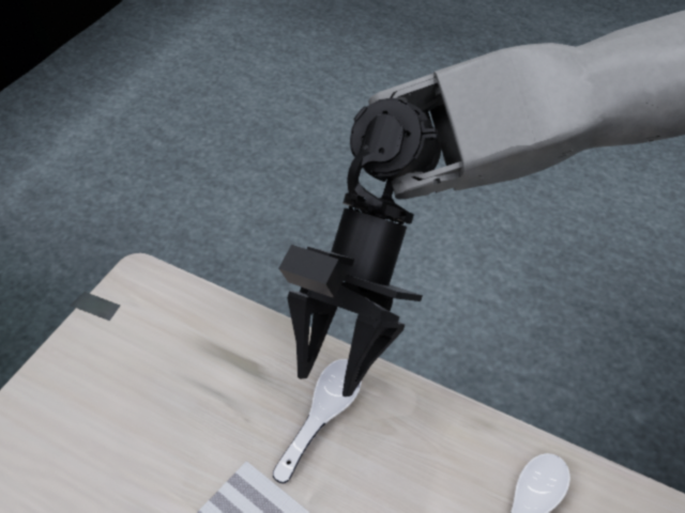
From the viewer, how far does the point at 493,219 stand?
5.813ft

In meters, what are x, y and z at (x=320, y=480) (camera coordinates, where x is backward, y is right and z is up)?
(-0.709, -0.020, -0.202)

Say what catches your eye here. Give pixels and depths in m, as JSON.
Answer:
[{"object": "white ceramic spoon", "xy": [330, 395], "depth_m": 0.759}]

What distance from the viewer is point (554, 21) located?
228.1cm

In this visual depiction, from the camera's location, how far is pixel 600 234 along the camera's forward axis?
1748 millimetres

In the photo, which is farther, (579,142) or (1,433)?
(1,433)

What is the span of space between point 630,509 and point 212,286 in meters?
0.464

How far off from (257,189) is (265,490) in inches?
46.60

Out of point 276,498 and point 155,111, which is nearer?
point 276,498

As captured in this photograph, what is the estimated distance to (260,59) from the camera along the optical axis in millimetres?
2141

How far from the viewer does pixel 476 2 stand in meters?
2.339

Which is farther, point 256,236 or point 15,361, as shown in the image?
point 256,236

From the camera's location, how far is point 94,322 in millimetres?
816

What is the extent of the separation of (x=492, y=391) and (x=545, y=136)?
0.929 m

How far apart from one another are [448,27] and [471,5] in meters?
0.135

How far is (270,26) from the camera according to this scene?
2.243 m

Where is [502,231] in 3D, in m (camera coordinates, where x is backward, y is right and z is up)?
(-1.749, 0.355, 0.056)

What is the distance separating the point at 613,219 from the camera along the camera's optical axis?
1778mm
